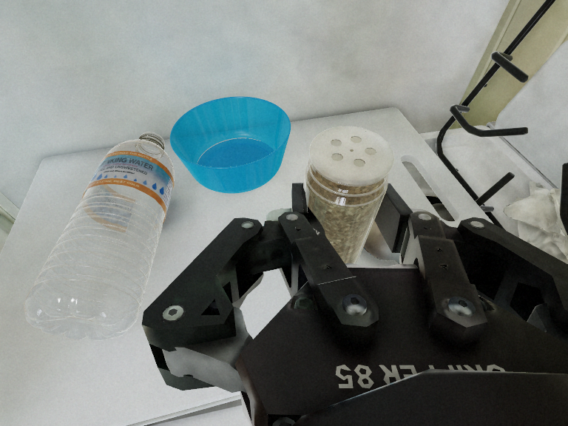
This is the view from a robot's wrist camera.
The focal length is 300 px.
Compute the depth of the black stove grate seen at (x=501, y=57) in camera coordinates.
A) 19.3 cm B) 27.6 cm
B
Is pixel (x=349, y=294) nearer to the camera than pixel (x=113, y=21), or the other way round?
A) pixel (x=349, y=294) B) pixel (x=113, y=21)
A
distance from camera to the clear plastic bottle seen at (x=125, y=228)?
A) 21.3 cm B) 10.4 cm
A
